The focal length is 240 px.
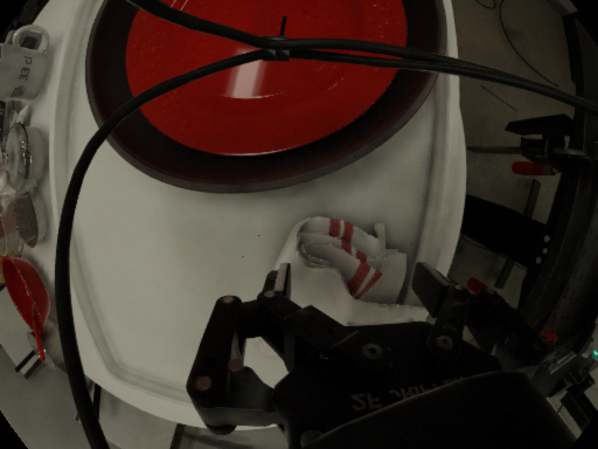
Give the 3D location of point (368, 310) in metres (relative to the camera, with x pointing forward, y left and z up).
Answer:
(0.208, -0.064, -0.079)

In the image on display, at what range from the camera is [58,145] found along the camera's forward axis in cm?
18.0

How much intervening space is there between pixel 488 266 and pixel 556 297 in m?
1.11

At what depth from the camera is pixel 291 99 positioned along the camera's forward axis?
0.18 m

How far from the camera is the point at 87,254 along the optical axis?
0.780 feet

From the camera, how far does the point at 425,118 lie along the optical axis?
0.19 meters

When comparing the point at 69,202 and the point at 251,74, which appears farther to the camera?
the point at 251,74

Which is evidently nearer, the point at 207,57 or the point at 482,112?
the point at 207,57

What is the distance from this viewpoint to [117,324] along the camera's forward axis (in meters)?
0.27

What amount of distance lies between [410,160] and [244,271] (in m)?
0.19

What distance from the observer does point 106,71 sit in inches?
5.74

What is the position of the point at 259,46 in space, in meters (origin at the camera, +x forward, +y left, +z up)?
(0.073, 0.015, 0.067)

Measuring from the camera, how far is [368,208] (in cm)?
21.3

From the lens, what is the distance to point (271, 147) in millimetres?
174

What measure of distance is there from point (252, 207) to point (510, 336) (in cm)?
20.8

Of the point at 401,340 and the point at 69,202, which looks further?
the point at 401,340

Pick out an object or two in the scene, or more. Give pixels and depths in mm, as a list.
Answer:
- red bowl [30,282]: 219 mm

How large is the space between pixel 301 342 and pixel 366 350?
0.03 meters
